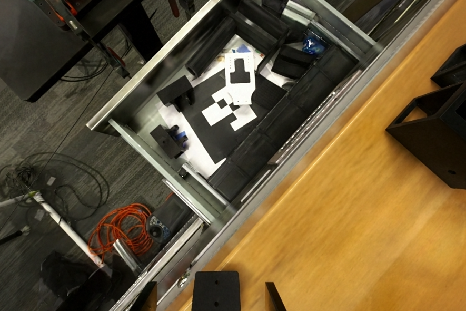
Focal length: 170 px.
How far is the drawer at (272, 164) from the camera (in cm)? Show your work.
Actual size ≈ 57.2 cm
Endpoints: (193, 253), (415, 5)
Size in the image = √((415 - 193)² + (253 - 5)²) = 333 px
Distance from the camera = focal length × actual size / size in the image = 170 × 57.2 / 333 = 29.2 cm
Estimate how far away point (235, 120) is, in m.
0.413
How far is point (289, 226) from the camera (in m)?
0.166
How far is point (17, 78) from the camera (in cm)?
33.7
